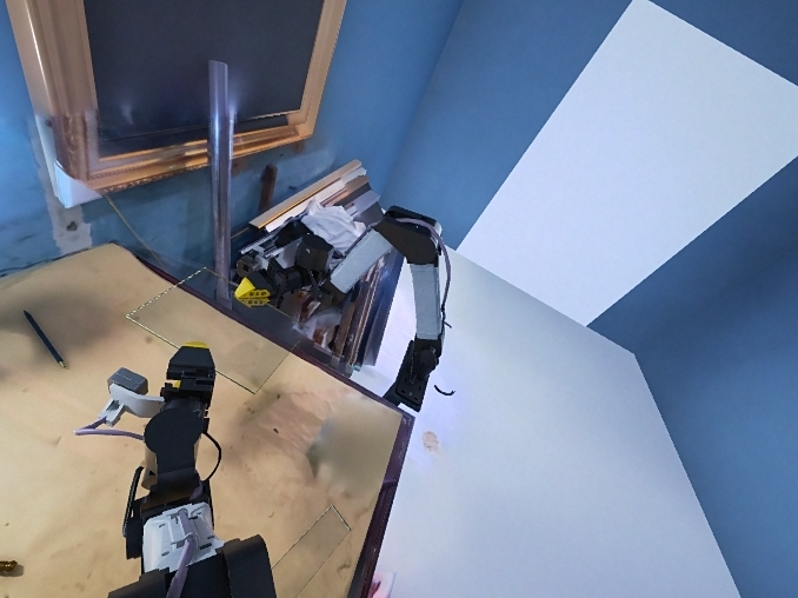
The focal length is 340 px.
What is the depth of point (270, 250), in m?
1.23
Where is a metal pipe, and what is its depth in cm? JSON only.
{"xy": [223, 245], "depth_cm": 94.4}
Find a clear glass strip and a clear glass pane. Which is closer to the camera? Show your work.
Clear glass strip: at (316, 538), depth ~ 55.3 cm
Clear glass pane: at (186, 310), depth ~ 61.6 cm
Depths: 55.3 < 61.6
Closer to the camera: clear glass strip
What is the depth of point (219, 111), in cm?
80.7
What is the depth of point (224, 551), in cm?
23.5
